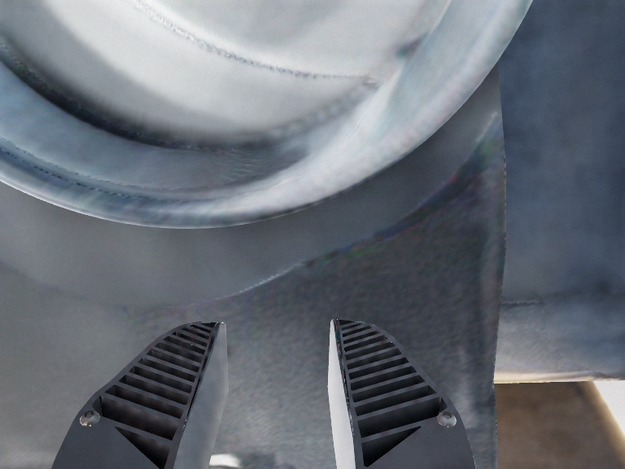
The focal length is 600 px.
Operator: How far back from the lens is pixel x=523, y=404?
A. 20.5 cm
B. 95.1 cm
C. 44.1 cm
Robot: C. 44.1 cm
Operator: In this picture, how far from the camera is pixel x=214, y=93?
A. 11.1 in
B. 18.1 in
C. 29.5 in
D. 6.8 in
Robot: D. 6.8 in
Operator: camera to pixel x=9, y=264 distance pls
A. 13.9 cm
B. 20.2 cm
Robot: B. 20.2 cm
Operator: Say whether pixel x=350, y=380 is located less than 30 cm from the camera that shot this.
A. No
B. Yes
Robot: B. Yes
